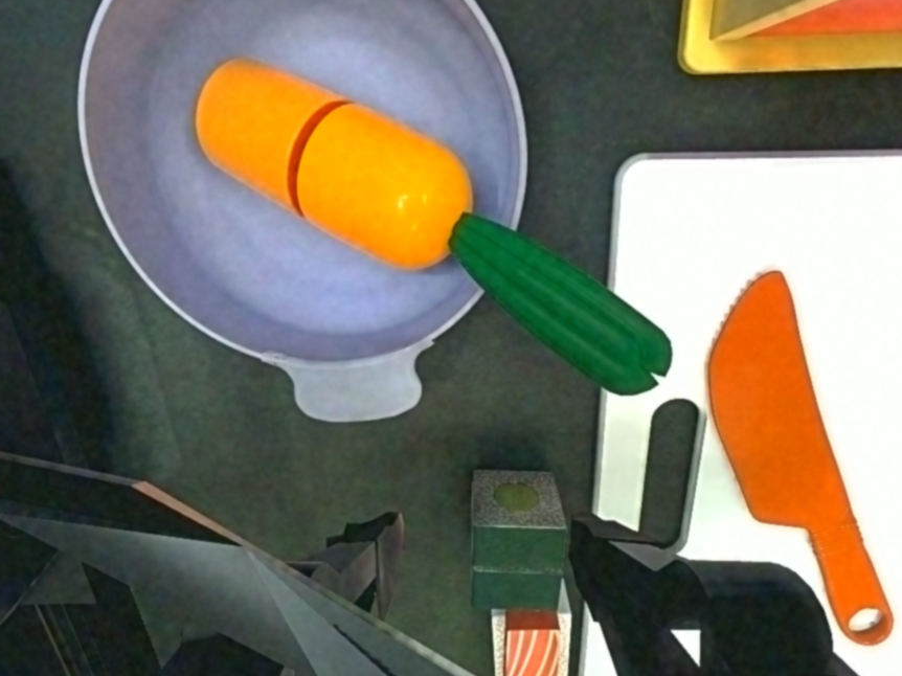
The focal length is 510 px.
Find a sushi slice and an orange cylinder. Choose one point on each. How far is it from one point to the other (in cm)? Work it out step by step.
Sushi slice: pixel (532, 526), depth: about 19.4 cm
Orange cylinder: pixel (261, 136), depth: about 13.4 cm
Offset across the image: about 15.0 cm
Depth offset = 19.4 - 13.4 = 6.0 cm
Total distance = sqrt(offset across the image^2 + depth offset^2) = sqrt(15.0^2 + 6.0^2) = 16.2 cm
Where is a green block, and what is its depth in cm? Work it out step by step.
Location: (497, 591)
Edges: (470, 572), (561, 575)
Apparent span = sqrt((561 - 470)^2 + (575 - 572)^2) = 91 px
Actual span: about 3.6 cm
Depth = focal length * actual span / apparent span = 510 * 3.6 / 91 = 20.2 cm
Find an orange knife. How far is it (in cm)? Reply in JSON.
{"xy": [774, 402], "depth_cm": 20.4}
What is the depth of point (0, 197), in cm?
18.9
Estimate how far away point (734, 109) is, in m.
0.175
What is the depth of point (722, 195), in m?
0.180
